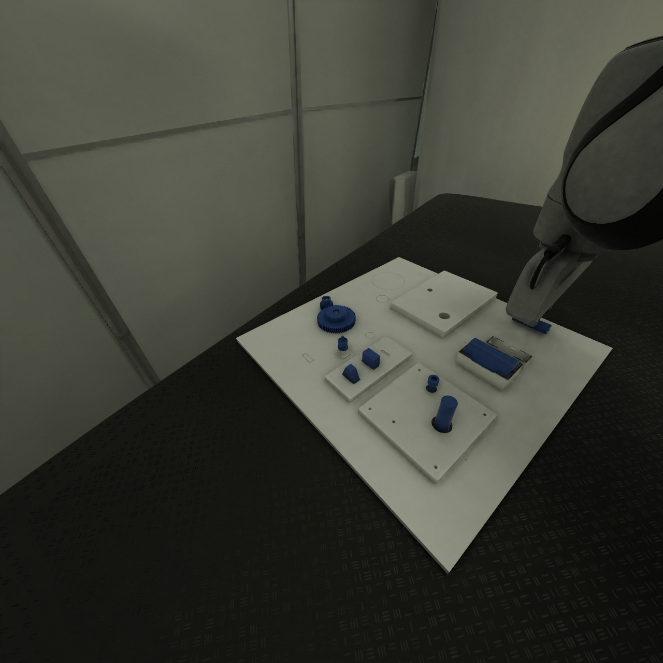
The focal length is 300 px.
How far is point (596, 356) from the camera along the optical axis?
1.342 ft

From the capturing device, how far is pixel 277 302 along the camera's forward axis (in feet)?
1.814

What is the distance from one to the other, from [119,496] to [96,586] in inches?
2.87

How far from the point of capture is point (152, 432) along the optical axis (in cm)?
36.2

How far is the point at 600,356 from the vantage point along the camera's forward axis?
1.341 feet

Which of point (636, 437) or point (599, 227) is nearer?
point (599, 227)

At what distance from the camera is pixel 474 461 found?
0.310 meters

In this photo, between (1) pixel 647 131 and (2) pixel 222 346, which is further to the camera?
(2) pixel 222 346

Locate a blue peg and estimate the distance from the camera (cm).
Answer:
(445, 407), 30.5 cm

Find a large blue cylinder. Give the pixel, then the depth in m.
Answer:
(493, 362), 0.374 m

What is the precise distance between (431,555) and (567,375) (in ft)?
0.936

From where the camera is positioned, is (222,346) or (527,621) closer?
(527,621)

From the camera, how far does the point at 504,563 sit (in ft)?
0.825

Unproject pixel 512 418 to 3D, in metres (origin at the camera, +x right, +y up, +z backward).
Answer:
(0.206, -0.099, -0.345)

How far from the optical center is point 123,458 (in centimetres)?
33.9

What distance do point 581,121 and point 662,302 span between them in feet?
1.294

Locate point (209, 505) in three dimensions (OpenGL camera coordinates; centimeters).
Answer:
(-11.9, -17.0, -29.7)

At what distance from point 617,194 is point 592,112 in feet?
0.473

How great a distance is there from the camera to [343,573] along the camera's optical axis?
25.2cm
